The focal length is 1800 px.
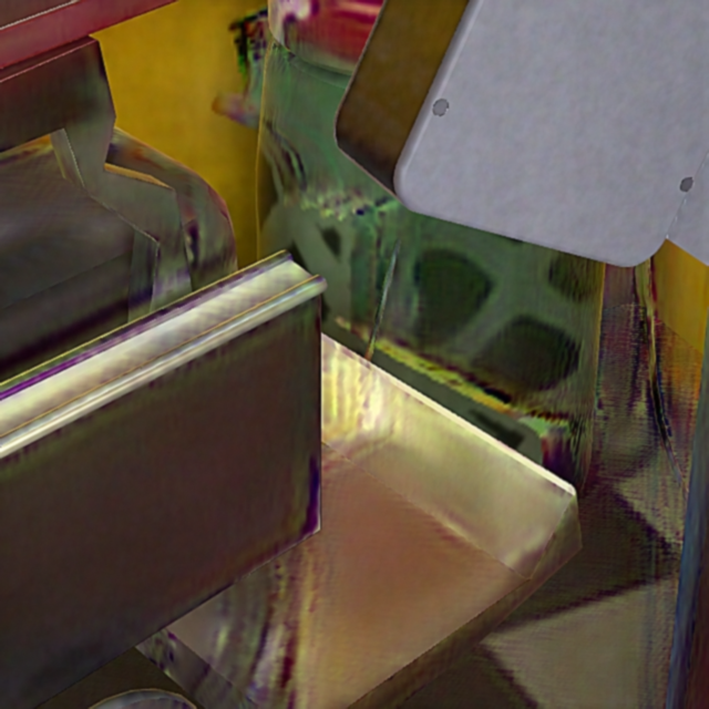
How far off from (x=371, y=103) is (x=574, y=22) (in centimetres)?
6.6

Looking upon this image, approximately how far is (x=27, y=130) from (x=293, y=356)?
0.540 ft

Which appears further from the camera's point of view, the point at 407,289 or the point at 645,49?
the point at 407,289

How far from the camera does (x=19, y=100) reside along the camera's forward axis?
0.70m

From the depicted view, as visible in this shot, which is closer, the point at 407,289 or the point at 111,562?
the point at 111,562

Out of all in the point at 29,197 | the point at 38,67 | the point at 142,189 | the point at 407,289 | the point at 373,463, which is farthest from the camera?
the point at 407,289

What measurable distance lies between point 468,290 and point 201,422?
783 millimetres

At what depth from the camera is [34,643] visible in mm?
769

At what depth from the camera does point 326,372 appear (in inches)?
55.11

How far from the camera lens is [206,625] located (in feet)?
4.04

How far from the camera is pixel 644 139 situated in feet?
1.88

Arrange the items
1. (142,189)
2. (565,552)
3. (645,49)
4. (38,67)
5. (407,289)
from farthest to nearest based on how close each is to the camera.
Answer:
(407,289)
(565,552)
(142,189)
(38,67)
(645,49)

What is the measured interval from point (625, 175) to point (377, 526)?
0.75 metres

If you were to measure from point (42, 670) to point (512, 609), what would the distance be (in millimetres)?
529

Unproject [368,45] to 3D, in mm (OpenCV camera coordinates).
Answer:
(4, -96, 558)

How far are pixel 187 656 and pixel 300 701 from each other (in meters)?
0.10

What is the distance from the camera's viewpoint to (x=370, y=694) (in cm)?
117.2

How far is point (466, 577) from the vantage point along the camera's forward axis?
1.25 meters

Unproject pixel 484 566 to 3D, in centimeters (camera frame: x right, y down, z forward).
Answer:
(9.1, 14.8, 126.0)

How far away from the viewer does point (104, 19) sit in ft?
2.31

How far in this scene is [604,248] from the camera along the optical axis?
1.931 ft

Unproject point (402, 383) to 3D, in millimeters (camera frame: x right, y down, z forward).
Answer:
(36, 22, 1345)

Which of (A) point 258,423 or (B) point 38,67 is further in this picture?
(A) point 258,423
